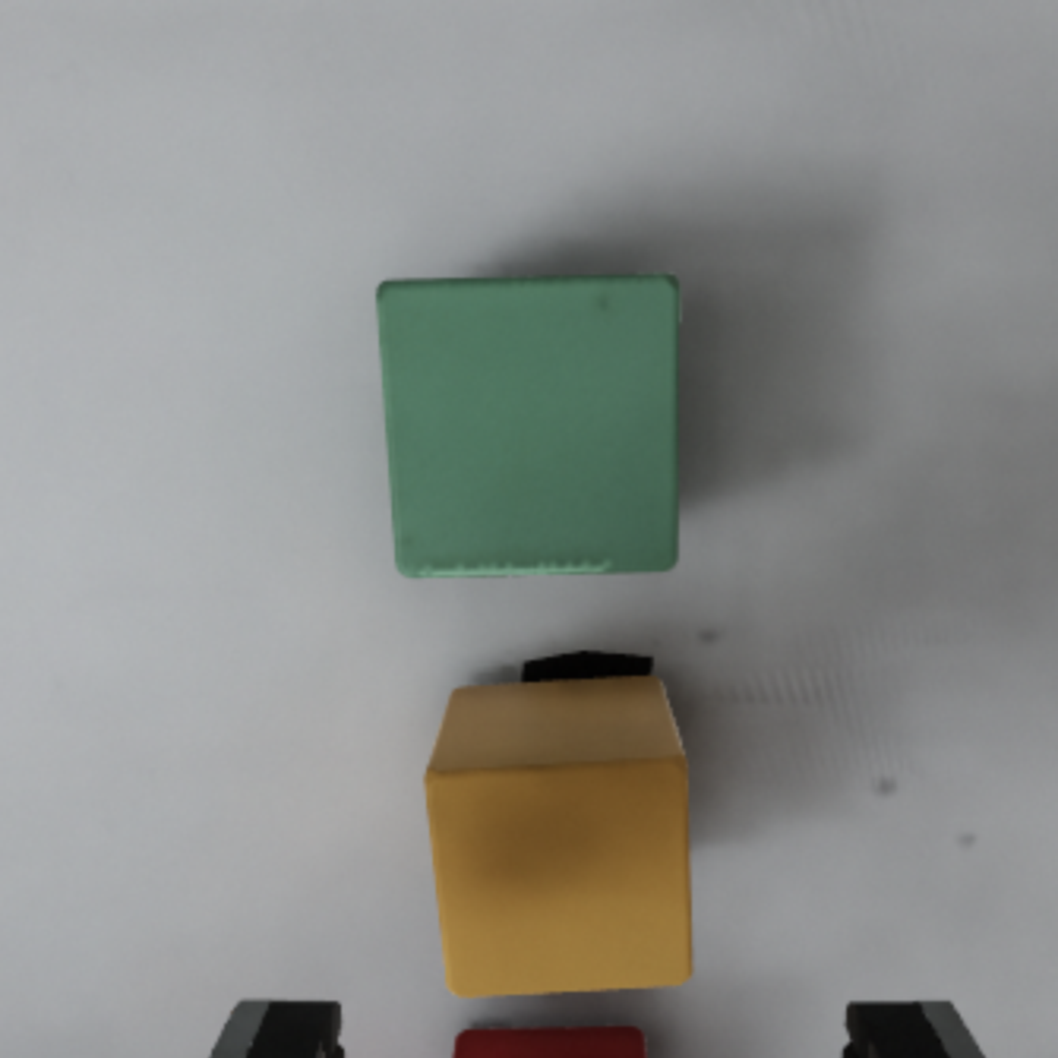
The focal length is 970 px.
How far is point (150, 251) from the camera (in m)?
0.192
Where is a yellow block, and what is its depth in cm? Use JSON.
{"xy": [522, 892], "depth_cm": 17.7}
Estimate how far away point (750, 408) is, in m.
0.200
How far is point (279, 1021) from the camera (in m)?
0.138
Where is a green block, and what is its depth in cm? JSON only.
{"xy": [585, 367], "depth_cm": 15.1}
